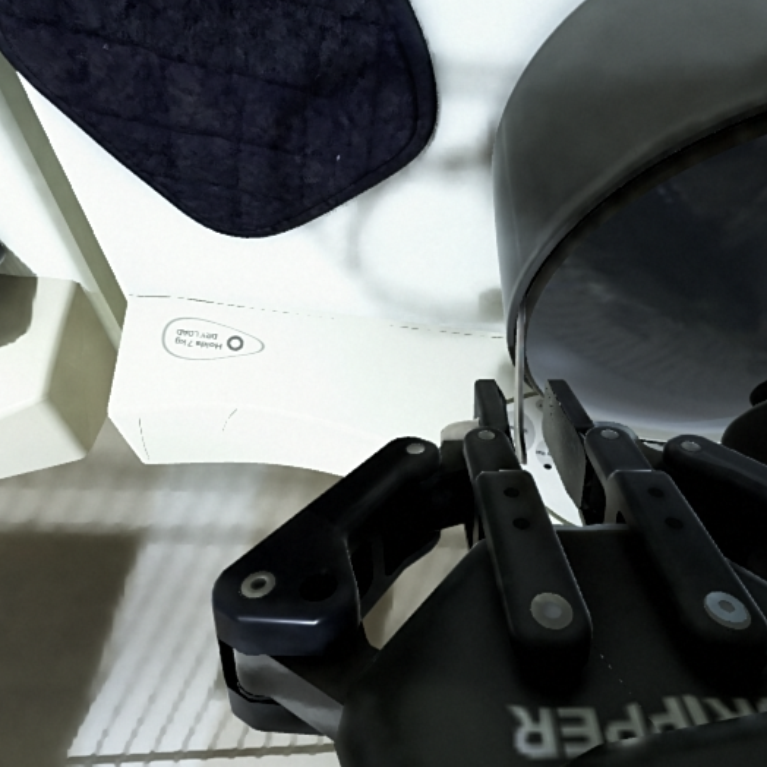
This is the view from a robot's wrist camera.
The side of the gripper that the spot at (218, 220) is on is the left.
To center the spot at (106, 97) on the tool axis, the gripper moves 0.175 m left and 0.110 m up.
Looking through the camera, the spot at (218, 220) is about 0.279 m away.
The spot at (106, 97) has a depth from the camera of 0.220 m.
